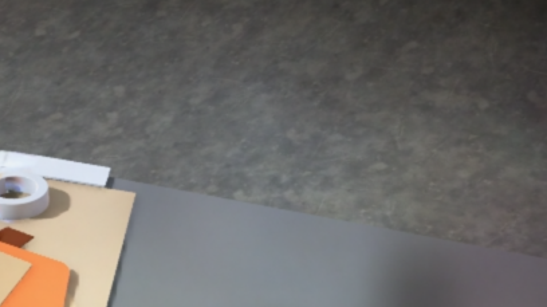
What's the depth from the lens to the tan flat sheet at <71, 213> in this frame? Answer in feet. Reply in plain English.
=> Approximately 7.7 feet.
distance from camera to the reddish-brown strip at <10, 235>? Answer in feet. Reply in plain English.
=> Approximately 7.5 feet.
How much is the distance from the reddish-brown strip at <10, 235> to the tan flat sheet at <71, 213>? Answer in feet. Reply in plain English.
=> Roughly 0.3 feet.
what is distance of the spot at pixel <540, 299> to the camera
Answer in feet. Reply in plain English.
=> It's 7.3 feet away.
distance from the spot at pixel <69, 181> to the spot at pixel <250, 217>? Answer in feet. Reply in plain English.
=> Estimated: 0.8 feet.
